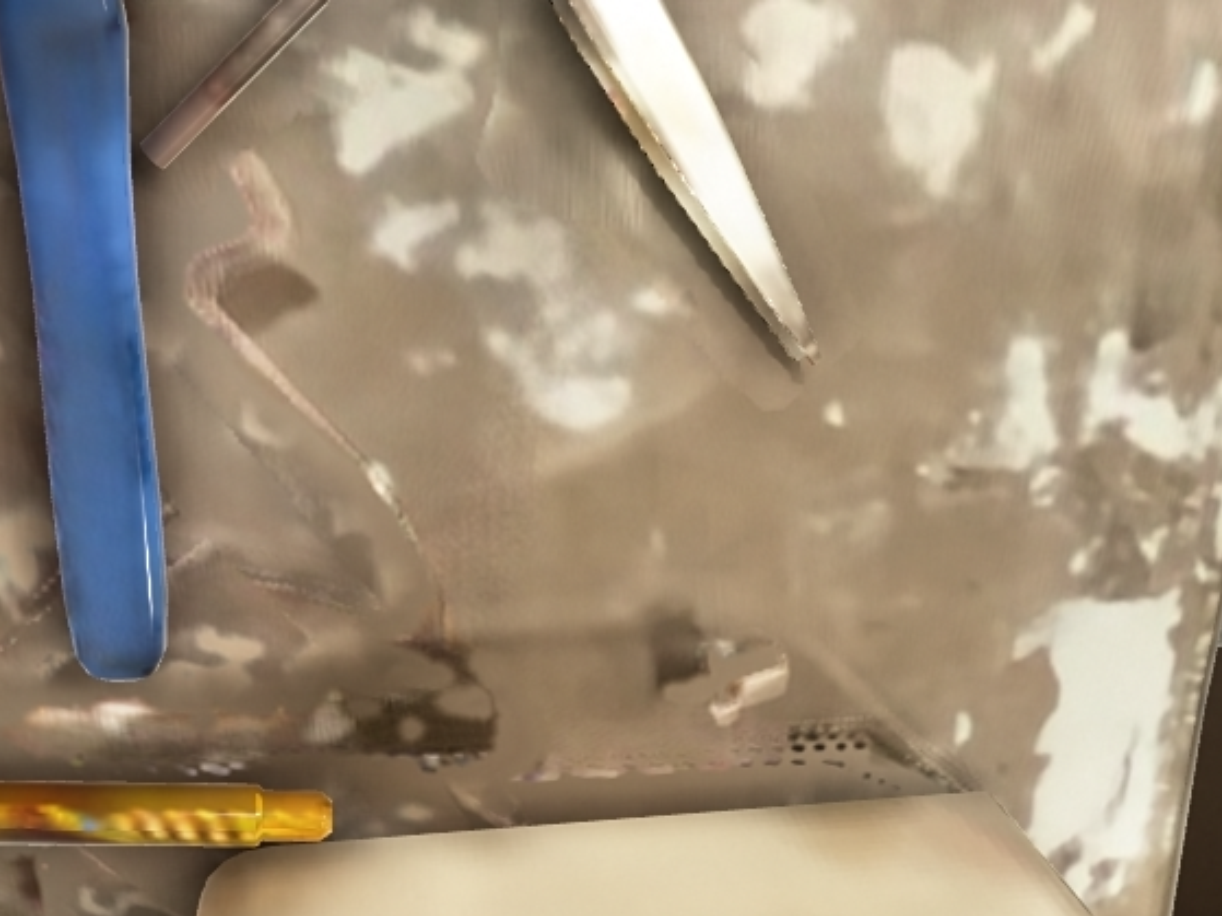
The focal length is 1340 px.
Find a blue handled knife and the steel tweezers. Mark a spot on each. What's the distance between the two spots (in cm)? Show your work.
Blue handled knife: at (90, 348), depth ≈ 18.7 cm
Steel tweezers: at (709, 169), depth ≈ 18.3 cm
Gap in the image plane ≈ 8.9 cm
Depth gap = 18.7 − 18.3 = 0.4 cm
Total distance = √(gap in the image plane² + depth gap²) = √(8.9² + 0.4²) = 8.9 cm
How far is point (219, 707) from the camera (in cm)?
22.9
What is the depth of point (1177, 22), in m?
0.185
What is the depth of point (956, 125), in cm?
19.0
